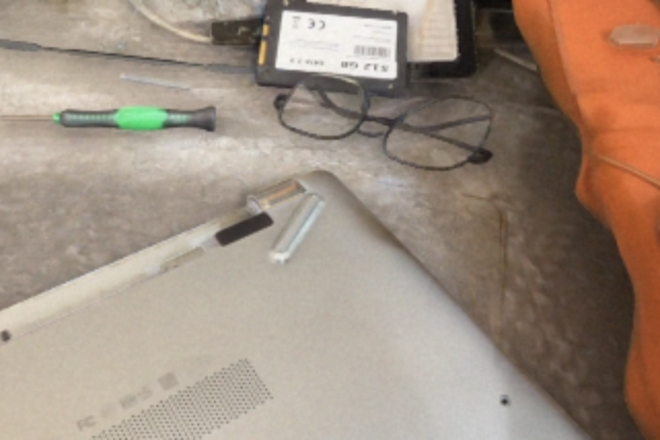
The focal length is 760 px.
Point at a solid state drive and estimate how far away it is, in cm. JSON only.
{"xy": [362, 58], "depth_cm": 50.9}
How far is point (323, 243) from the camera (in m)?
0.378
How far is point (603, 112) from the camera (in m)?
0.336
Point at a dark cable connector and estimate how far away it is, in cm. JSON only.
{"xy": [249, 27], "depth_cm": 53.3}
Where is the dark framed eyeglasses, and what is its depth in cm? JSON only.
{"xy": [451, 142], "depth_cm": 45.3}
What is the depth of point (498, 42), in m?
0.546
